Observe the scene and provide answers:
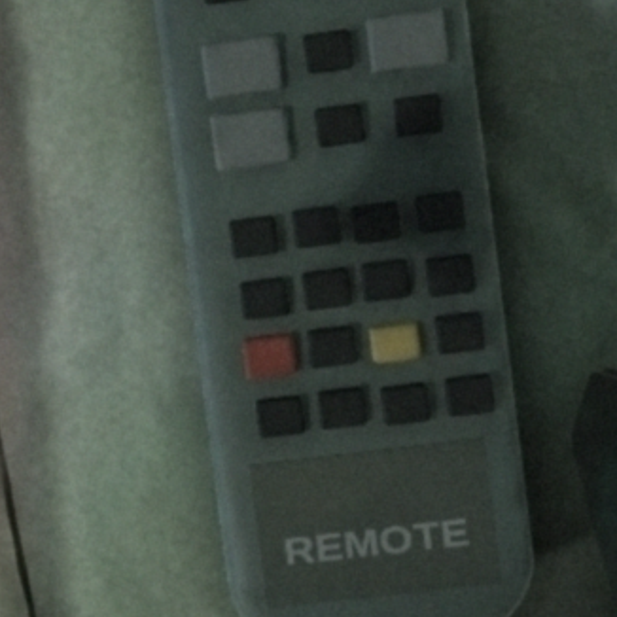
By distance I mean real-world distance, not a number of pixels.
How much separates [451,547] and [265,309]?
4.3 centimetres

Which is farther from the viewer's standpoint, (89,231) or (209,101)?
(89,231)

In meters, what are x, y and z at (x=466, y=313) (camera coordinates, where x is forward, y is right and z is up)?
(0.155, 0.022, -0.001)

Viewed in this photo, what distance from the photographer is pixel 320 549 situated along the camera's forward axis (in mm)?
158

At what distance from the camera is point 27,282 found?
0.584 feet

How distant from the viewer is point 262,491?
15.7 cm

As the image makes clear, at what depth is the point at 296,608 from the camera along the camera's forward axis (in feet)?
0.52

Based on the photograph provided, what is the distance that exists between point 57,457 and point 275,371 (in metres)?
0.05

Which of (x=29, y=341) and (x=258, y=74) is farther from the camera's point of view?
(x=29, y=341)

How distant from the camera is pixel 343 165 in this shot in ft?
0.51

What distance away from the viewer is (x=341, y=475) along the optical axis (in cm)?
15.7

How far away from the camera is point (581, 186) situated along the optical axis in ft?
0.58

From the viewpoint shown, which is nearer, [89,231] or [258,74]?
[258,74]

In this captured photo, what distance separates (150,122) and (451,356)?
0.06 metres

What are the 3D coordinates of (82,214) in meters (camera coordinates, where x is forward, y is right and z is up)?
(0.176, -0.037, 0.015)

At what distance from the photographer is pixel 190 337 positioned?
0.18 metres

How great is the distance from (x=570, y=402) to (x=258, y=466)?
54 mm

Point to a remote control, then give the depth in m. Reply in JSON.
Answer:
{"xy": [394, 199], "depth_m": 0.156}
